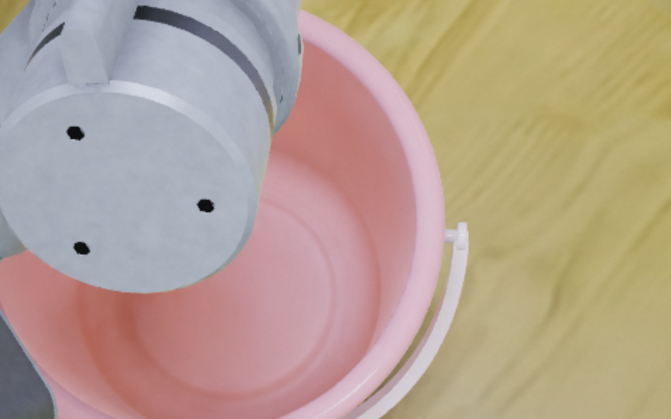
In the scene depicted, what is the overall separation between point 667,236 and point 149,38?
544 millimetres

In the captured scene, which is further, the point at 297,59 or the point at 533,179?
the point at 533,179

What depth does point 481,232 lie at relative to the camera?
0.888 meters

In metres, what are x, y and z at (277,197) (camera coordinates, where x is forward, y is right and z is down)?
(0.890, -0.031, -0.006)

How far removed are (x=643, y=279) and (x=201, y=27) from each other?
0.523 metres

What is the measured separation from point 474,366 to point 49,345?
0.233m

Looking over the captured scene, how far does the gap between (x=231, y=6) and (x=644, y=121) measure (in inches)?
20.43

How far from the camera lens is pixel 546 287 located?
0.880m

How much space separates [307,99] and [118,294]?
165mm

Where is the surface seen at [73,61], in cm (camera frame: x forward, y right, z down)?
(37.4, -5.9, -3.4)

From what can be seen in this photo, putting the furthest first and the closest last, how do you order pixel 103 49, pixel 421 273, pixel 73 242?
pixel 421 273, pixel 73 242, pixel 103 49

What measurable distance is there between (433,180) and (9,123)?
34.6 cm

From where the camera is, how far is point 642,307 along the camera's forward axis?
0.877m

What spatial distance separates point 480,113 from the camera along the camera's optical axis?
90.5 cm

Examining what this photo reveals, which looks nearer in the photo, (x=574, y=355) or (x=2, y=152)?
(x=2, y=152)

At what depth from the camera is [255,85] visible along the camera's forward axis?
0.408 metres

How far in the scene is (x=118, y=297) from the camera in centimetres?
87.8

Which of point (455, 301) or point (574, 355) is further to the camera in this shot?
point (574, 355)

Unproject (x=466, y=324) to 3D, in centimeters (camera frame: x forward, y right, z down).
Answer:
(87.6, 7.0, 6.1)

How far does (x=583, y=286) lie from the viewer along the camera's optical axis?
880mm

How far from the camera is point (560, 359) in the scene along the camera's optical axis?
871 mm

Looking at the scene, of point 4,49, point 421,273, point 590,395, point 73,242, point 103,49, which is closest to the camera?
point 103,49

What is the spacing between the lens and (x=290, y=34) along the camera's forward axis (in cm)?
43.2
